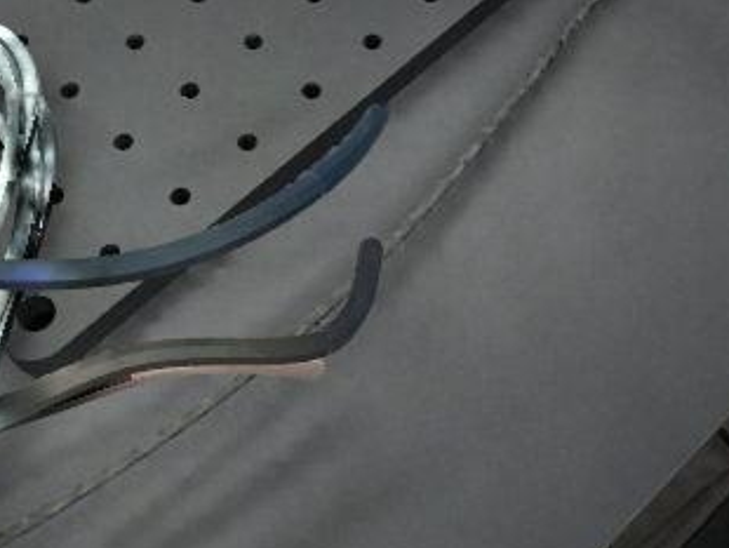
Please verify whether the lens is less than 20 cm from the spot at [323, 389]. No
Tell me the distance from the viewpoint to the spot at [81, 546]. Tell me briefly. Roughly 24.7 cm from the viewpoint.
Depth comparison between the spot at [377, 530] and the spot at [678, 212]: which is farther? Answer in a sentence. It would be the spot at [678, 212].
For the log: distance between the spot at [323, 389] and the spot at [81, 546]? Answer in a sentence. It's about 7.4 cm.
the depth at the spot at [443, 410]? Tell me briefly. Depth: 26.6 cm.
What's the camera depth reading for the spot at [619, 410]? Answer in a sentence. Its depth is about 26.8 cm.
